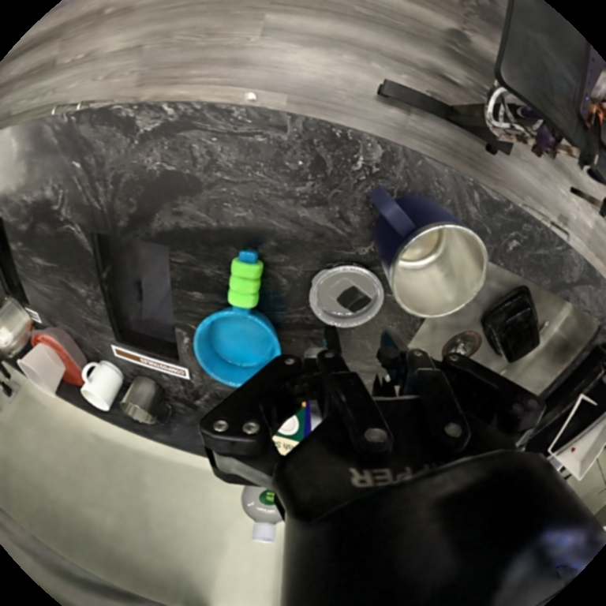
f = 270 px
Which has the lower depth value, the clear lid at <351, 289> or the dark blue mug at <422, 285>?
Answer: When the clear lid at <351, 289> and the dark blue mug at <422, 285> are compared by distance to the camera, the closer is the dark blue mug.
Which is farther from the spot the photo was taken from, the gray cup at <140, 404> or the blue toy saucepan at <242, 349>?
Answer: Checking the gray cup at <140, 404> against the blue toy saucepan at <242, 349>, the farther from the camera turns out to be the gray cup.
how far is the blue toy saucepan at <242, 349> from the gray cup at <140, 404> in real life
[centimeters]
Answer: The estimated distance from the blue toy saucepan at <242, 349> to the gray cup at <140, 404> is 28.2 centimeters.
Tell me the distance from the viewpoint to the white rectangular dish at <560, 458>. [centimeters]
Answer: The distance between the camera and the white rectangular dish at <560, 458> comes out to 37.1 centimeters.
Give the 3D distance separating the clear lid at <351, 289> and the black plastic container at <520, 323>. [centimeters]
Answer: Taking depth into account, the clear lid at <351, 289> and the black plastic container at <520, 323> are 46.0 centimeters apart.
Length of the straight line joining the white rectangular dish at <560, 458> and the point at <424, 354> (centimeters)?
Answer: The straight-line distance between the white rectangular dish at <560, 458> and the point at <424, 354> is 75.7 centimeters.
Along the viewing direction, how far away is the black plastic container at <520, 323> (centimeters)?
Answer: From where the picture was taken, the black plastic container at <520, 323> is about 46.3 centimeters away.
